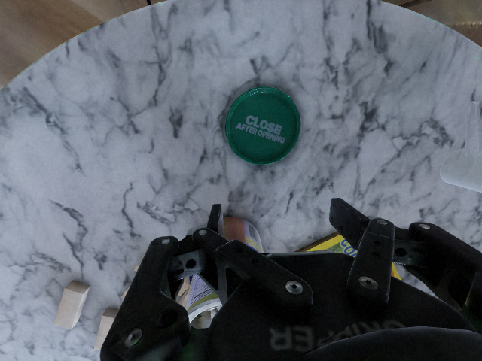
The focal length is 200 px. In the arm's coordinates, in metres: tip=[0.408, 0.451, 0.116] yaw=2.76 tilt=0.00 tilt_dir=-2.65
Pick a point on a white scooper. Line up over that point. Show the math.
White scooper: pixel (465, 164)
Spot straight below the gripper: (259, 176)
Offset right in the picture ≈ 0.236 m
Offset up in the picture ≈ 0.010 m
Picture right, in the arm's axes = (cos(yaw), sin(yaw)) = (cos(2.76), sin(2.76)) = (-0.928, 0.372)
Picture up, in the arm's axes = (-sin(yaw), cos(yaw)) = (-0.372, -0.928)
Move = offset right · picture right + offset up · picture up = 0.236 · (-0.928, 0.372) + 0.010 · (-0.372, -0.928) = (-0.223, 0.079) m
Target = tip + move = (0.408, 0.451) + (-0.223, 0.079) = (0.185, 0.530) m
Distance to move = √((-0.223)² + 0.079²) = 0.237 m
Lined up already (within 0.02 m)? 0.237 ≥ 0.02, so no
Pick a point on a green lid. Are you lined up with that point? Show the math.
Green lid: pixel (248, 138)
Spot straight below the gripper: (259, 176)
Offset right in the picture ≈ -0.012 m
Offset up in the picture ≈ 0.048 m
Picture right, in the arm's axes = (cos(yaw), sin(yaw)) = (cos(2.76), sin(2.76)) = (-0.928, 0.372)
Picture up, in the arm's axes = (-sin(yaw), cos(yaw)) = (-0.372, -0.928)
Move = offset right · picture right + offset up · picture up = -0.012 · (-0.928, 0.372) + 0.048 · (-0.372, -0.928) = (-0.007, -0.049) m
Target = tip + move = (0.408, 0.451) + (-0.007, -0.049) = (0.401, 0.402) m
Distance to move = √((-0.007)² + (-0.049)²) = 0.049 m
Lined up (within 0.02 m)? 0.049 ≥ 0.02, so no
